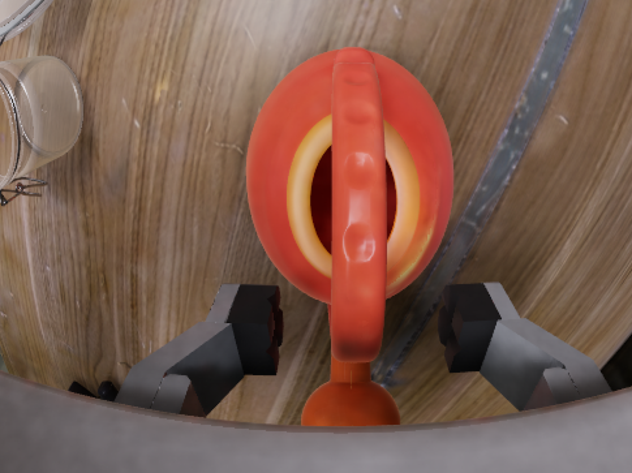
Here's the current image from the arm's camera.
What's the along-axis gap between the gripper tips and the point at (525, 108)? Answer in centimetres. Around 14.9 centimetres to go.
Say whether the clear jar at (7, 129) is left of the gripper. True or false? true
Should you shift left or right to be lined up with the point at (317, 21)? Left, as far as I can tell.
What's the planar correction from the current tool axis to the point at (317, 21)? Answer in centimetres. Move the gripper 2.0 centimetres left and 8.0 centimetres up.
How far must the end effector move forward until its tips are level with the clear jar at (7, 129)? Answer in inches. About 5.3 inches, forward only.
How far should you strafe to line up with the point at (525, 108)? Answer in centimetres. Roughly 11.6 centimetres right for the point at (525, 108).
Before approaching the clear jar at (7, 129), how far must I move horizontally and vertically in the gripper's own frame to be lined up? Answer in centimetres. It's 26.5 centimetres left and 4.0 centimetres up.
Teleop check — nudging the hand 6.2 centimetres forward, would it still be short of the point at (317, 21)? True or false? true
